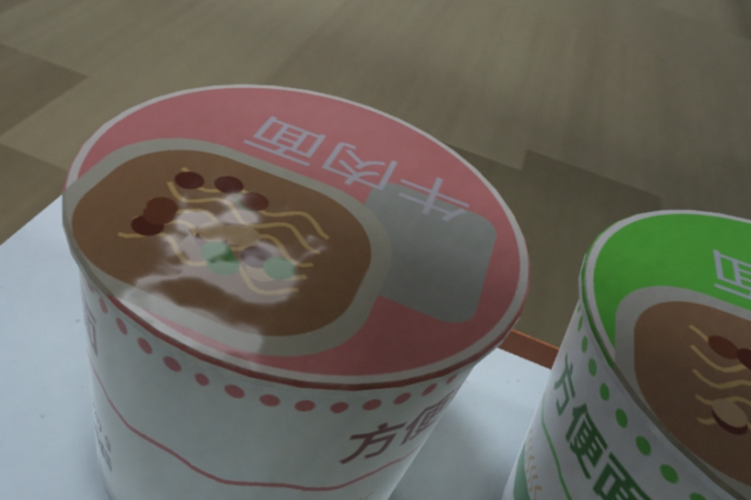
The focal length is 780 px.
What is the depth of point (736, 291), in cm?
22.3
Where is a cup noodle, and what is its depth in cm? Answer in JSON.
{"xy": [253, 267], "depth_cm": 19.0}
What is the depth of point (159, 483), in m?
0.21
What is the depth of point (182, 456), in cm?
19.6
